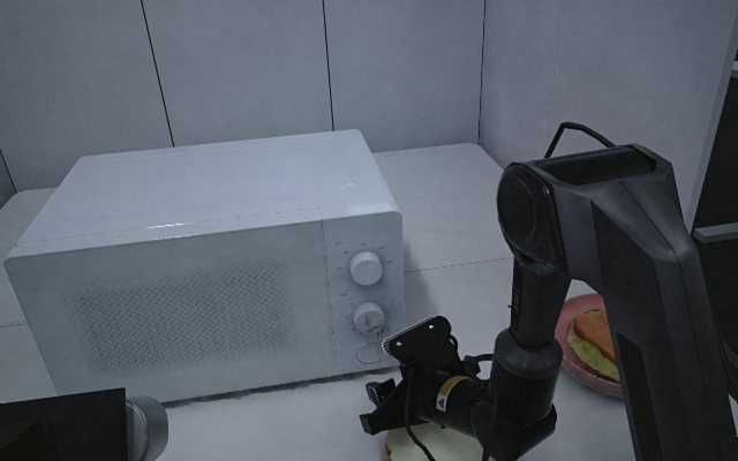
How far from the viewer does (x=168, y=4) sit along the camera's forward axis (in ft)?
4.357

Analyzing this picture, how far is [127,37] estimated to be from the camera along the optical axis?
1344mm

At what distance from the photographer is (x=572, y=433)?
0.698m

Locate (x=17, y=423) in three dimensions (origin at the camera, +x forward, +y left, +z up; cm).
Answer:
(14.3, 8.8, -4.8)

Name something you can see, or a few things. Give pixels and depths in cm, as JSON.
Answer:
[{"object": "lettuce", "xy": [584, 352], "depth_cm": 78.7}, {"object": "white microwave oven", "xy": [248, 271], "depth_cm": 68.6}]

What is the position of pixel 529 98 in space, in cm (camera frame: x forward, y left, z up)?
(123.0, -34.5, 28.3)

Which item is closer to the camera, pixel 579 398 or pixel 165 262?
pixel 165 262

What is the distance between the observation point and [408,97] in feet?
4.993

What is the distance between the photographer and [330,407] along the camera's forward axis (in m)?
0.754

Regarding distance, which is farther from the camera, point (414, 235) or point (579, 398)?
point (414, 235)

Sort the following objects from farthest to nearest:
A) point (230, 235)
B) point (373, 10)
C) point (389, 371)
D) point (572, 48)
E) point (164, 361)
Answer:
point (373, 10) > point (572, 48) > point (389, 371) > point (164, 361) > point (230, 235)

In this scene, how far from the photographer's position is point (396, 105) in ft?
5.011

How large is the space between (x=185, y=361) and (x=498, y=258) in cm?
58.5

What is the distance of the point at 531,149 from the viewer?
1.254 meters

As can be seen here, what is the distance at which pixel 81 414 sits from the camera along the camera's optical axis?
0.150m

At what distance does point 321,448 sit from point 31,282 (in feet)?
1.263

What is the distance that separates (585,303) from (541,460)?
0.305m

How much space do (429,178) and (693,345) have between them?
43.15 inches
